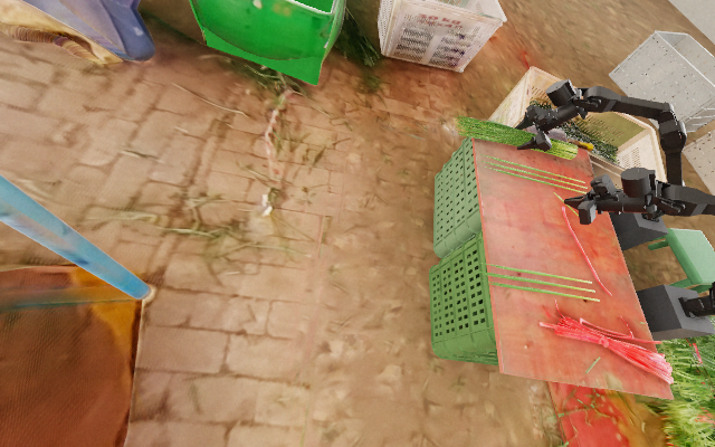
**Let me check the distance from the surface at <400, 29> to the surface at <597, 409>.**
198.4 centimetres.

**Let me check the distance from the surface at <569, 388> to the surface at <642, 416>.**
31.0 centimetres.

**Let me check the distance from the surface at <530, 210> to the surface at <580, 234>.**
18.9 centimetres.

